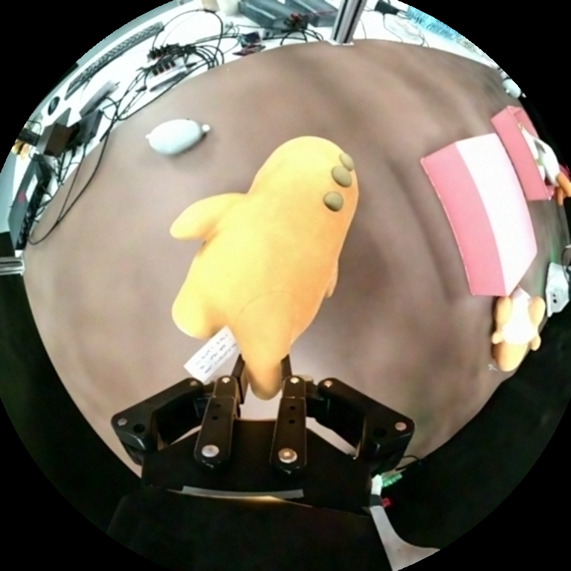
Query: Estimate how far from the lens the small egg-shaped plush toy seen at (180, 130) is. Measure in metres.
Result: 0.240 meters
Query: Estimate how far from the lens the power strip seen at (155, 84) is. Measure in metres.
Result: 0.253 meters
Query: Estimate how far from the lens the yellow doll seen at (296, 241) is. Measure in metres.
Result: 0.153 meters
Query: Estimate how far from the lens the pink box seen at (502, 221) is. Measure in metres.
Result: 0.228 meters
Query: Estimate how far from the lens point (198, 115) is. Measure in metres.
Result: 0.289 meters
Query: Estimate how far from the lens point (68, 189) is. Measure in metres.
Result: 0.284 meters
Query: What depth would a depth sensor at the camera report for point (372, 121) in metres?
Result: 0.302 meters
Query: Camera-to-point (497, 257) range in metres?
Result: 0.242 meters
